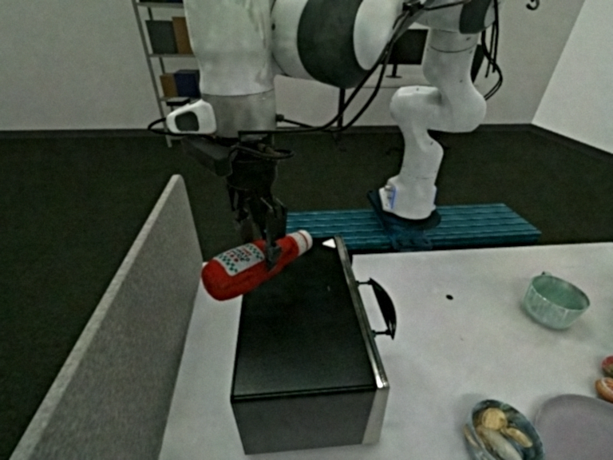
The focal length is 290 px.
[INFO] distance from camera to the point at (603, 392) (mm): 599
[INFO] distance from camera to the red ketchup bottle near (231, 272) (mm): 434
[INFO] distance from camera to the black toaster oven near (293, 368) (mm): 442
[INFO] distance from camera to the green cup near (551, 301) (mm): 825
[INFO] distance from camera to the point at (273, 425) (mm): 455
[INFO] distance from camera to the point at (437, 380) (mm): 641
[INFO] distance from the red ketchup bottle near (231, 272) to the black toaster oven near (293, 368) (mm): 172
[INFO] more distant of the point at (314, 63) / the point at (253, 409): point at (253, 409)
